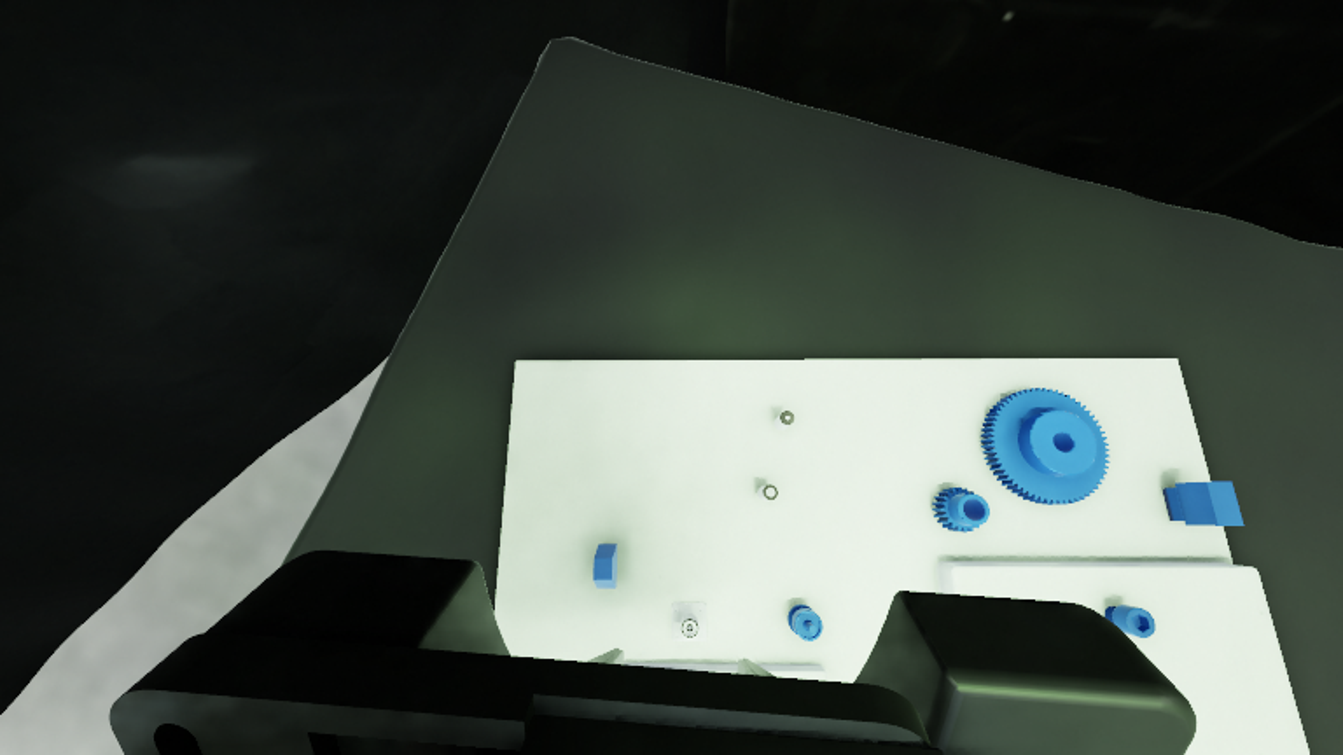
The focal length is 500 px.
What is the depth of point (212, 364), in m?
0.774
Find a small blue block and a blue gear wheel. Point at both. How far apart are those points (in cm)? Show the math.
Small blue block: pixel (1189, 504), depth ≈ 25.3 cm
Blue gear wheel: pixel (1064, 455), depth ≈ 25.6 cm
Gap in the image plane ≈ 6.6 cm
Depth gap = 25.6 - 25.3 = 0.3 cm
Straight-line distance = √(gap in the image plane² + depth gap²) = √(6.6² + 0.3²) = 6.6 cm
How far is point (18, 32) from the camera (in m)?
0.403
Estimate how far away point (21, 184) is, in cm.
47.8
